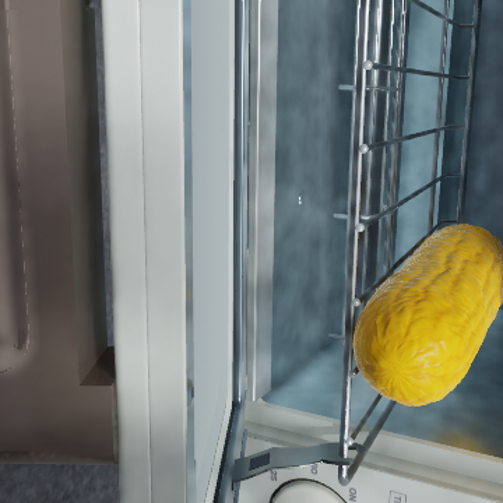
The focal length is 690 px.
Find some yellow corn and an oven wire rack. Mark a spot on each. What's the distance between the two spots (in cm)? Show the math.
Yellow corn: at (398, 358), depth ≈ 19.3 cm
Oven wire rack: at (350, 313), depth ≈ 21.2 cm
Gap across the image ≈ 1.7 cm
Depth gap = 21.2 − 19.3 = 1.9 cm
Straight-line distance = √(gap across the image² + depth gap²) = √(1.7² + 1.9²) = 2.5 cm
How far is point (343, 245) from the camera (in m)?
0.36
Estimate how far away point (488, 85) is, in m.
0.43
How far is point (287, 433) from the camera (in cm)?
28.1
